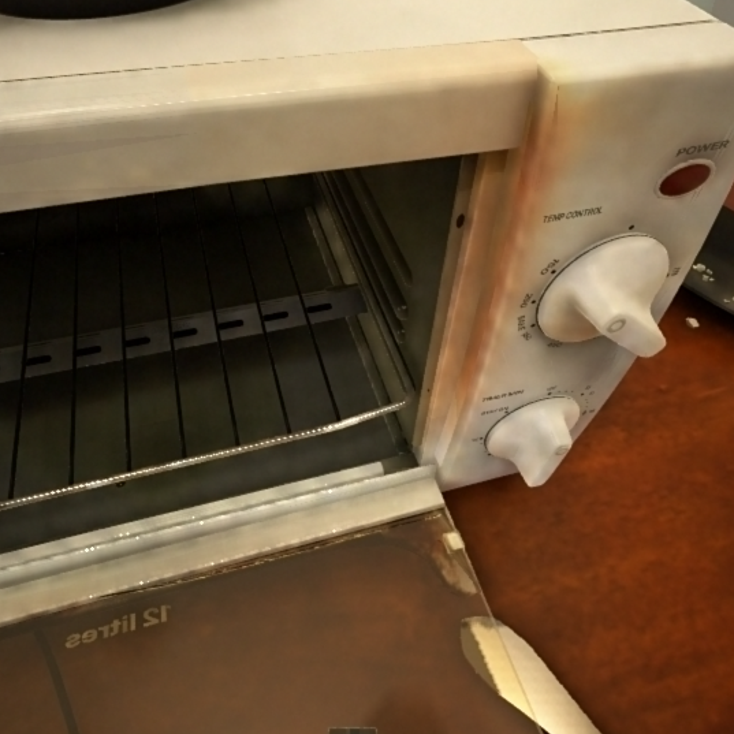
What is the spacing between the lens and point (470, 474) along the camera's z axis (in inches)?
9.57

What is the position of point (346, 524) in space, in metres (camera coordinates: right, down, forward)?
(-0.009, 0.066, 0.229)

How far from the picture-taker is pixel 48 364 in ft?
0.82

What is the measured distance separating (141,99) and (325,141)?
3.4 cm

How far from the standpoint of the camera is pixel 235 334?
0.868 ft

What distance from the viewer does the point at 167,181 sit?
10.8 cm

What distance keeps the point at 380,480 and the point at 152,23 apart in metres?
0.18

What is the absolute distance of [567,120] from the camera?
0.12 meters

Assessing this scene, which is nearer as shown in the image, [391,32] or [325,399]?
[391,32]

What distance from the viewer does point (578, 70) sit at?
110 millimetres

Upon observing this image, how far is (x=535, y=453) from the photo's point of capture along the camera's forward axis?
21.1 centimetres

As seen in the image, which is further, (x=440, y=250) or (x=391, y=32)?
(x=440, y=250)

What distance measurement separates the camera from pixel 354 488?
23.4cm

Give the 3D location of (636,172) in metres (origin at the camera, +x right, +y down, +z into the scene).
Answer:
(0.064, -0.046, 0.133)

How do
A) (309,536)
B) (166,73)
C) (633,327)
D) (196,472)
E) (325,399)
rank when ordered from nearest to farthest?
(166,73)
(633,327)
(309,536)
(196,472)
(325,399)

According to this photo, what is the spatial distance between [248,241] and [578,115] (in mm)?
262

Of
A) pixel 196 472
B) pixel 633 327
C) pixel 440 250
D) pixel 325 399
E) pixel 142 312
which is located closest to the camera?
pixel 633 327

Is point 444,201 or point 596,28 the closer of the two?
point 596,28

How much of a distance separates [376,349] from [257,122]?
0.599 feet

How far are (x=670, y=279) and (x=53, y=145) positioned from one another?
16.6 cm

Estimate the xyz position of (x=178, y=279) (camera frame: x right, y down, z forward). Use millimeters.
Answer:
(-111, -51, 324)

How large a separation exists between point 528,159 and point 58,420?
0.24 metres

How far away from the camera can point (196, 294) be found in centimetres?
31.7
